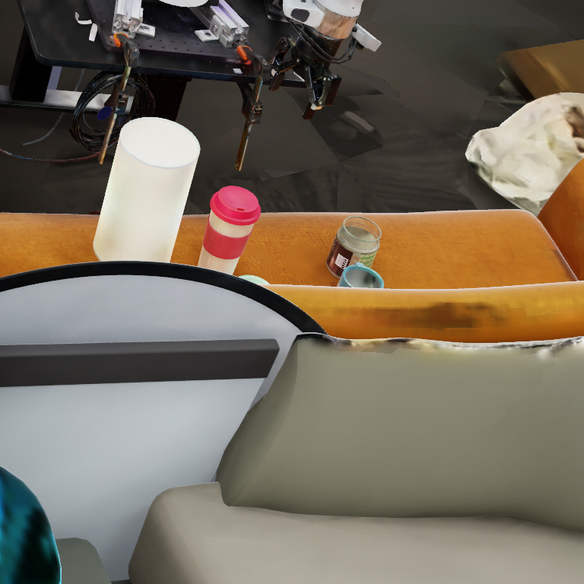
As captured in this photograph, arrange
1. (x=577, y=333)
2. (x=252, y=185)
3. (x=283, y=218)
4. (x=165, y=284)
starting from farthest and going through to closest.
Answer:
(x=252, y=185)
(x=283, y=218)
(x=577, y=333)
(x=165, y=284)

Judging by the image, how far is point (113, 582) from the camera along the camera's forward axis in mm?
3596

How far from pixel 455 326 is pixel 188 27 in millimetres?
983

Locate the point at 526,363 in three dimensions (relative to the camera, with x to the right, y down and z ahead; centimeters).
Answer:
(36.2, 11.1, 340.1)

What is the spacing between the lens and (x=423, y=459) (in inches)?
135.58

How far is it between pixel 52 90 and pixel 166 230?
148.4cm

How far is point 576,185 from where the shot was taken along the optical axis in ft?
15.245

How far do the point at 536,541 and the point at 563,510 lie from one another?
0.231 feet

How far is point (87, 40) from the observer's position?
414.5 centimetres

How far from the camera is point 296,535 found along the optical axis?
345.0 centimetres

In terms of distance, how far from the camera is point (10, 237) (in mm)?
4115

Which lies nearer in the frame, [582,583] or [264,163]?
[582,583]

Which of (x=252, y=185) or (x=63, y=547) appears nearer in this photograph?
(x=63, y=547)

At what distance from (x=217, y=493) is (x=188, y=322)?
0.321m

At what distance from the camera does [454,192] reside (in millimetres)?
5541

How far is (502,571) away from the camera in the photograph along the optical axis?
3479mm

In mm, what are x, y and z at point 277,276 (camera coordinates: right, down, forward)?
(-27, -30, 4253)
